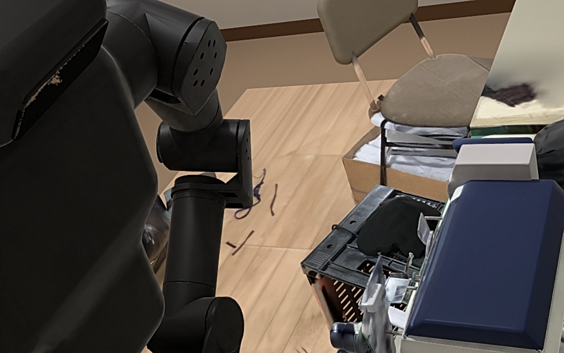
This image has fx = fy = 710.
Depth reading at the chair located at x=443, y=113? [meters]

About 2.1 metres.

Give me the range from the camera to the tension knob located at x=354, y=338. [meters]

Somewhere near 0.7 metres.

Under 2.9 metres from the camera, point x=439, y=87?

yes

